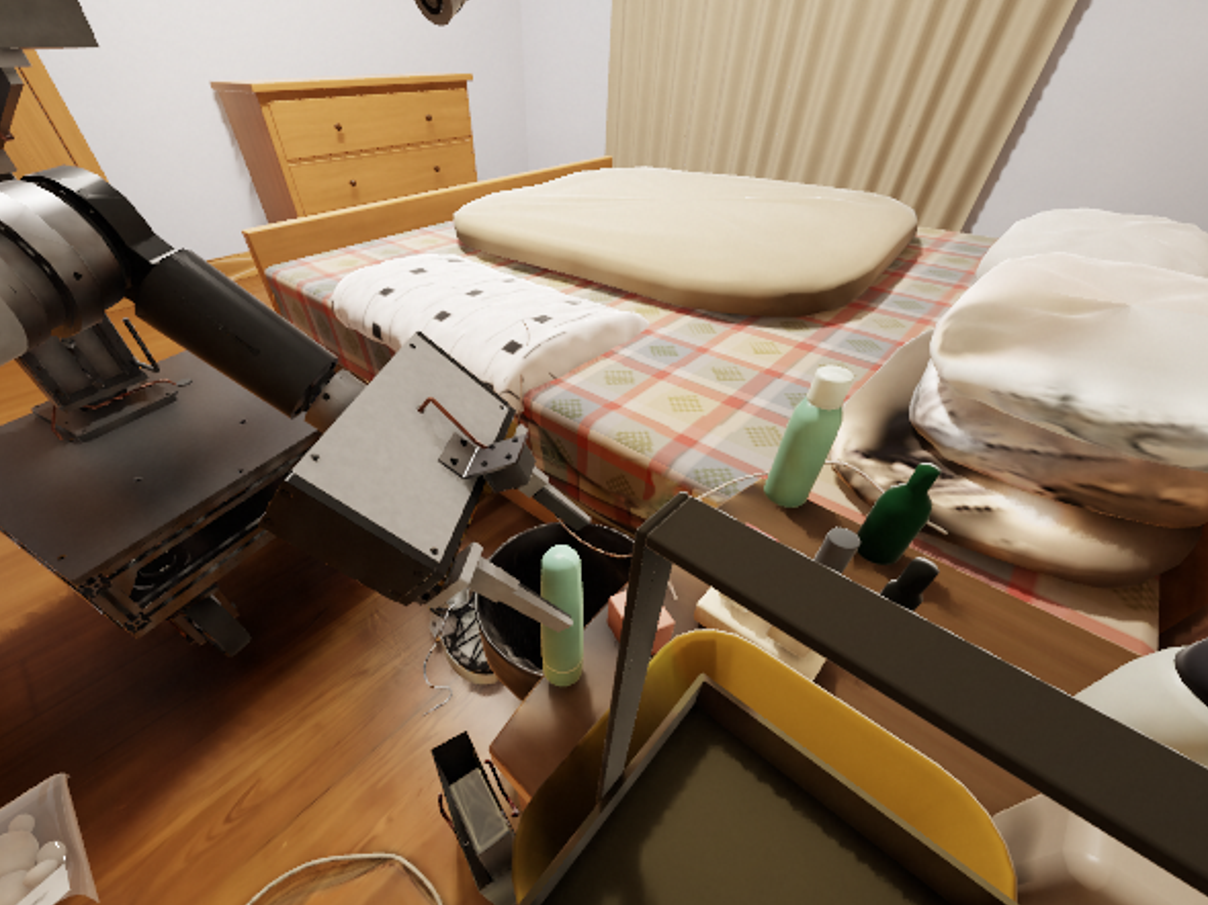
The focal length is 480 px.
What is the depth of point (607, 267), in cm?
120.3
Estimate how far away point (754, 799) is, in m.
0.281
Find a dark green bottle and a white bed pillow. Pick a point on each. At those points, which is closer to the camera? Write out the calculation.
Dark green bottle: pixel (885, 527), depth ≈ 47.7 cm
White bed pillow: pixel (1084, 336), depth ≈ 56.1 cm
Compare the depths: 47.7 < 56.1
Closer to the camera: dark green bottle
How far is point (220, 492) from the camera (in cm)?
74.9
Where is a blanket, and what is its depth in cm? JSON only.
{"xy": [443, 287], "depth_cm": 112.3}
